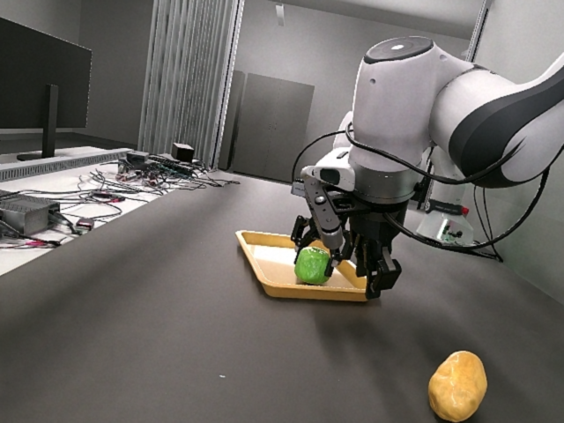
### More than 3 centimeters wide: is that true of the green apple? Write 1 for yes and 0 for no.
1

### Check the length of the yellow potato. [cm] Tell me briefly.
Looks like 9.1 centimeters.

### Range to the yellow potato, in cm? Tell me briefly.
Depth: 46.2 centimeters.

